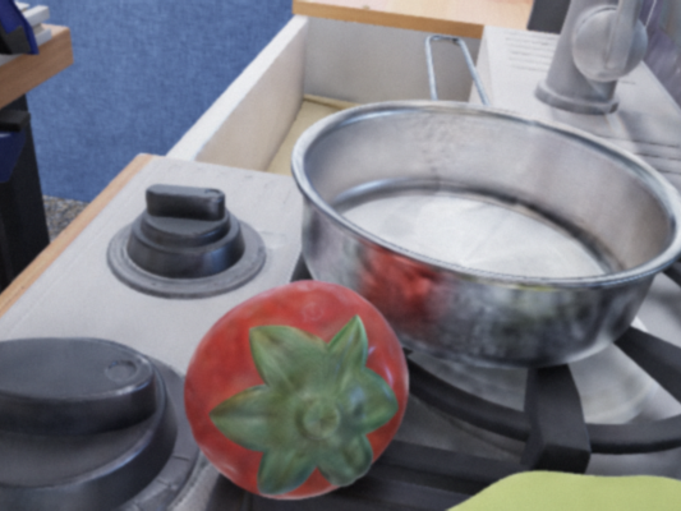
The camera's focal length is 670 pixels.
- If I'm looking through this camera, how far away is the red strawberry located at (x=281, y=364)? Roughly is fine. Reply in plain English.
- I'd estimate 4 in.
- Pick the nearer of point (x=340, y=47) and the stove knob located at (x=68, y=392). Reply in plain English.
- The stove knob located at (x=68, y=392) is the nearer one.
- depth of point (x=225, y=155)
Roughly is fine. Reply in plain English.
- About 15 in.
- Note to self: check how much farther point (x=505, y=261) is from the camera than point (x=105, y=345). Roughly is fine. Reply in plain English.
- Something like 2 in.
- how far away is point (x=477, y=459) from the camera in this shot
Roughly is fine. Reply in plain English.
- Its depth is about 6 in.
